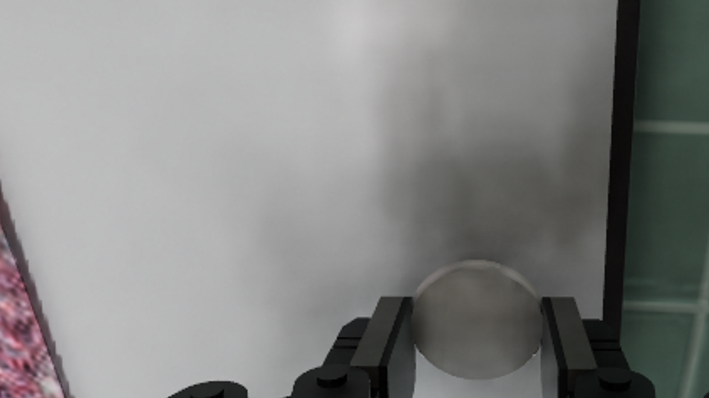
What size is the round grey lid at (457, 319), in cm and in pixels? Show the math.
Physical size ≈ 2.8 cm
Edge pixels: (410, 319), (541, 319)
Size in pixels = 541 - 410 = 131 px
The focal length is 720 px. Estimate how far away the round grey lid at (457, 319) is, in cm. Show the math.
Depth = focal length · physical size / size in pixels = 720 · 2.8 / 131 = 15.4 cm
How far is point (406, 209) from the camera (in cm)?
16.8
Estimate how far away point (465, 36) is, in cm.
15.1
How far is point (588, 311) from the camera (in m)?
0.18
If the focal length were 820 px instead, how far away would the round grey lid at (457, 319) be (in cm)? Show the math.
Depth = focal length · physical size / size in pixels = 820 · 2.8 / 131 = 17.5 cm
